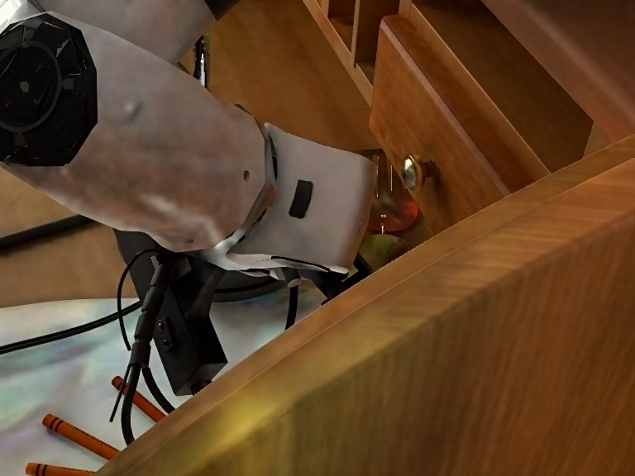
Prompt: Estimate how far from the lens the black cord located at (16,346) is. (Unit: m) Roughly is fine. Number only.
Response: 0.65

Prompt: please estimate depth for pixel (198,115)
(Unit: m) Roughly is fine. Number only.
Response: 0.44

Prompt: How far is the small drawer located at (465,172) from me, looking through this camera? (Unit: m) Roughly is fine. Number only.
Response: 0.49

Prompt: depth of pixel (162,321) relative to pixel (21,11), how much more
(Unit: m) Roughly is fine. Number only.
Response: 0.10

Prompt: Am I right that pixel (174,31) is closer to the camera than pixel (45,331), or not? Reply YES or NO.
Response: YES

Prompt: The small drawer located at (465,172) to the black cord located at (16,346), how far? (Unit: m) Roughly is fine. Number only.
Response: 0.35

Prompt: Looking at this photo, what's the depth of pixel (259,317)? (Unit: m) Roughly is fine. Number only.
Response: 0.70

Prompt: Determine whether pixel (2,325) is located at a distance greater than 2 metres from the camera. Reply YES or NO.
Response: NO

